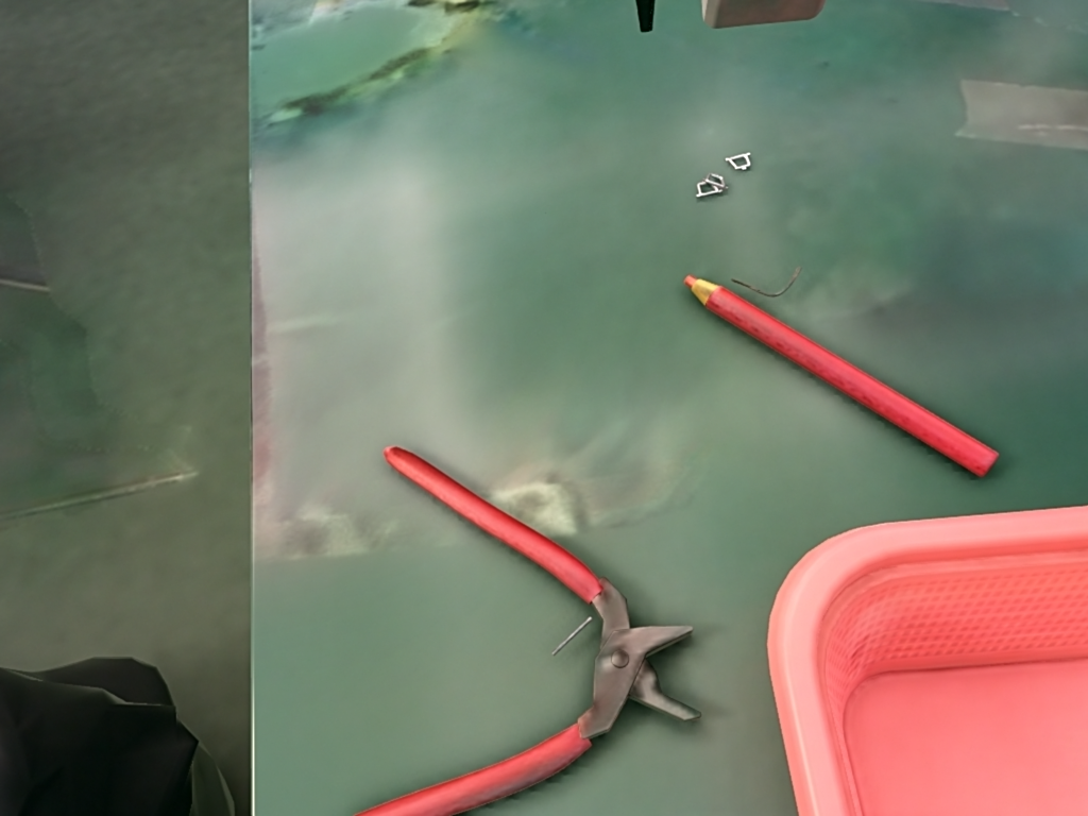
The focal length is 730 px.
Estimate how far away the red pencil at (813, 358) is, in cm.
27.9
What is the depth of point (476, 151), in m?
0.374
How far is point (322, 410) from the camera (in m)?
0.308
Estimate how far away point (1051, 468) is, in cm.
27.4
